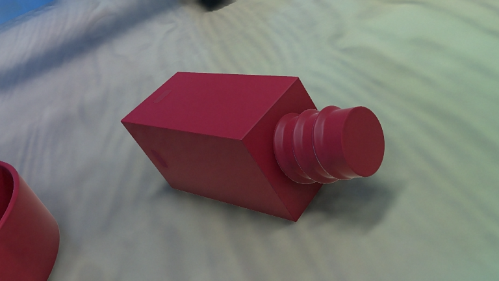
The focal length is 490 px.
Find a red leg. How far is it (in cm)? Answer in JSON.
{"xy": [266, 159], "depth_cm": 15.5}
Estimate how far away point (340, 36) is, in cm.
25.9
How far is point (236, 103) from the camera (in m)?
0.168
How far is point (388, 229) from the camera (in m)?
0.146
